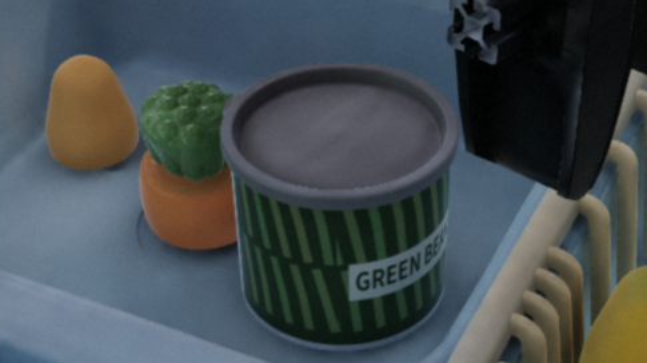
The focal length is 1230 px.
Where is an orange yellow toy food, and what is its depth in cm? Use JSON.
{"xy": [84, 86], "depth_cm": 40.6}
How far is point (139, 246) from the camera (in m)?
0.39
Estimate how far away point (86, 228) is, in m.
0.40
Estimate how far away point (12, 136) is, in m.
0.44
